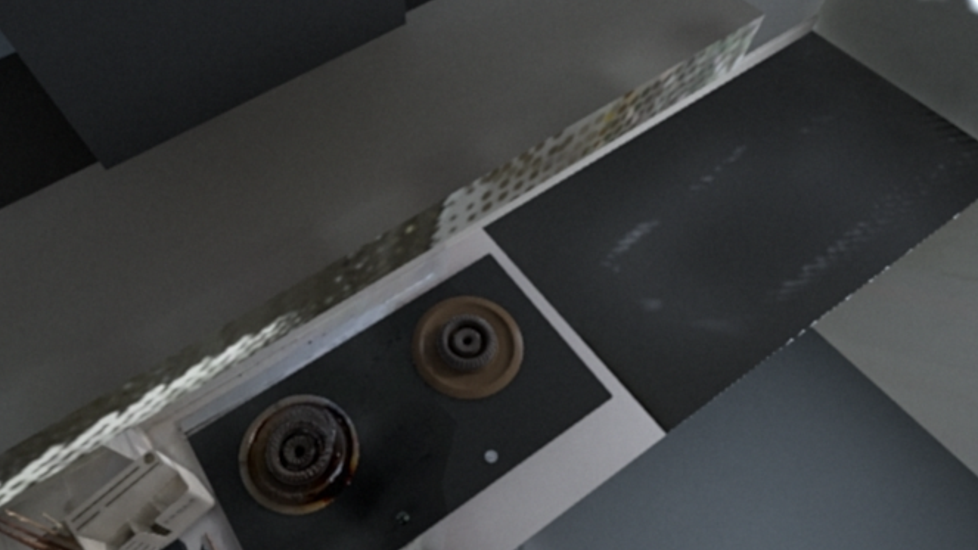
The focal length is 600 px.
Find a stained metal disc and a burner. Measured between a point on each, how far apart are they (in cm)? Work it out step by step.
Stained metal disc: pixel (340, 435), depth ≈ 115.8 cm
Burner: pixel (325, 450), depth ≈ 112.1 cm
Gap in the image plane ≈ 3.0 cm
Depth gap = 115.8 - 112.1 = 3.7 cm
Straight-line distance = √(gap in the image plane² + depth gap²) = √(3.0² + 3.7²) = 4.8 cm
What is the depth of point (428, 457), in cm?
113.8
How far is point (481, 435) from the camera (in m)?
1.15
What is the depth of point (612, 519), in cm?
189.3
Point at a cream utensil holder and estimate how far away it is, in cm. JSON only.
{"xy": [139, 515], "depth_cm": 103.2}
